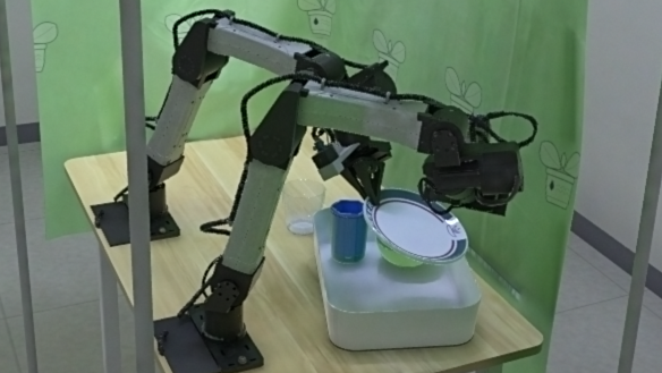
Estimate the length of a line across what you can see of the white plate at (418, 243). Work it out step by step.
Physical size ≈ 18.9 cm
Edge pixels: (366, 198), (463, 256)
Size in the image = sqrt((463 - 366)^2 + (256 - 198)^2) = 113 px
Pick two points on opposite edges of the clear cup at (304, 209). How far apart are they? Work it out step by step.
Physical size ≈ 11.5 cm
Edge pixels: (304, 179), (304, 235)
Size in the image = 235 - 179 = 56 px
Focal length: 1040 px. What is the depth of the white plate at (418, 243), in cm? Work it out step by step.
Depth = focal length * physical size / size in the image = 1040 * 18.9 / 113 = 173.9 cm
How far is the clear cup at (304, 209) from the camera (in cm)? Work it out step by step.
Depth = focal length * physical size / size in the image = 1040 * 11.5 / 56 = 213.6 cm
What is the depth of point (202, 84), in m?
1.880
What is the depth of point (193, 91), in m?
1.883
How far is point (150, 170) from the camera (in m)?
1.972
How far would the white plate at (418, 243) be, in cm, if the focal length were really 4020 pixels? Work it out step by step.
Depth = focal length * physical size / size in the image = 4020 * 18.9 / 113 = 672.4 cm
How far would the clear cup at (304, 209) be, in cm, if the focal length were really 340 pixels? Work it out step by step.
Depth = focal length * physical size / size in the image = 340 * 11.5 / 56 = 69.8 cm
